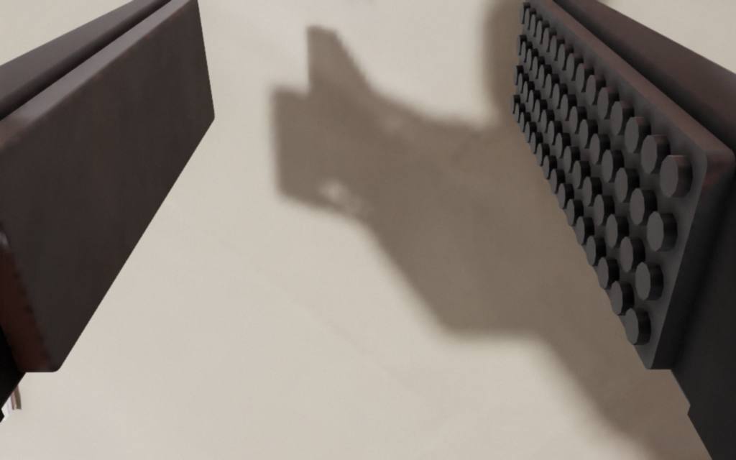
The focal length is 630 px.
[request] Has point (482, 213) got more than 0.36 m of space between it and the camera? (Y/N)
[reply] N
[request] Has point (638, 33) got more than 0.03 m of space between it and the camera? (Y/N)
[reply] Y
[request] Has point (375, 130) got more than 0.1 m of space between it and the camera? (Y/N)
[reply] Y
[request] Has point (410, 386) got more than 0.37 m of space between it and the camera? (Y/N)
[reply] N
[request] Has point (309, 106) got more than 0.3 m of space between it and the camera? (Y/N)
[reply] N
[request] Has point (185, 380) got more than 0.19 m of space between it and the camera? (Y/N)
[reply] Y
[request] At what distance from the camera does point (286, 69) appear? [meters]
[reply] I'd say 0.180 m.
[request] What's the length of the vector from point (309, 106) to point (482, 213)? [meters]
[reply] About 0.062 m.
